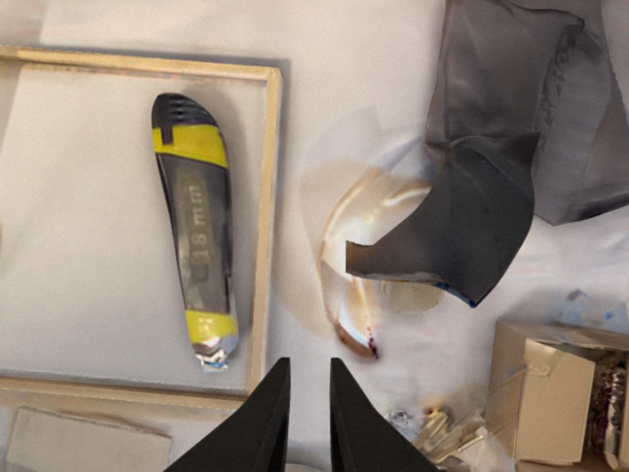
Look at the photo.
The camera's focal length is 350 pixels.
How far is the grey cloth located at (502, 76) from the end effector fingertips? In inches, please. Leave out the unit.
7.8
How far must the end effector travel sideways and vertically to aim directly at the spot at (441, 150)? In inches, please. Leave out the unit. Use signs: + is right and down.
[+2.9, -2.1]
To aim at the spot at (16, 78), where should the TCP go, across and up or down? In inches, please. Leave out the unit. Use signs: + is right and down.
[-7.2, -3.6]
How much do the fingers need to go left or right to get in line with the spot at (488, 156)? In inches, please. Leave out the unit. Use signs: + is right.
+3.4
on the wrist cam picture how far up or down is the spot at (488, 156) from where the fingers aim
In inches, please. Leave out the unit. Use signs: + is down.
-2.1
